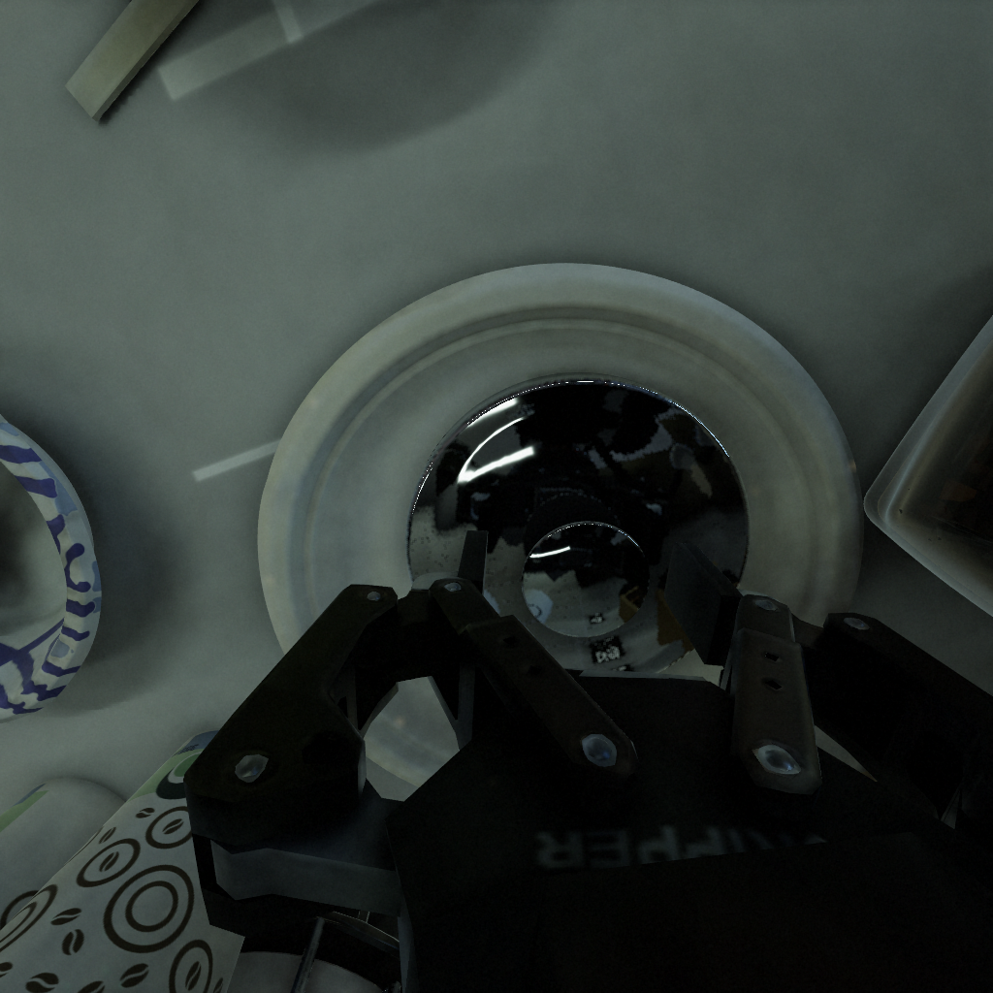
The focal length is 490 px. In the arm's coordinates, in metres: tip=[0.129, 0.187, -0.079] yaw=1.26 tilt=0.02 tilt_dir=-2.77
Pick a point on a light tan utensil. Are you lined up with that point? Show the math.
Light tan utensil: pixel (123, 60)
Where the gripper would land: (570, 544)
Offset right in the image ~ -0.153 m
Offset up in the image ~ 0.145 m
Image right, in the arm's axes = (cos(yaw), sin(yaw)) = (cos(1.26), sin(1.26)) = (0.306, 0.952)
Image up, in the arm's axes = (-sin(yaw), cos(yaw)) = (-0.952, 0.306)
Move = offset right * image right + offset up * image up = -0.153 * (0.306, 0.952) + 0.145 * (-0.952, 0.306) = (-0.185, -0.101) m
New position = tip + move = (0.129, 0.187) + (-0.185, -0.101) = (-0.056, 0.086) m
Length of the move = sqrt((-0.185)**2 + (-0.101)**2) = 0.211 m
Lined up (within 0.02 m)? 0.211 >= 0.02, so no
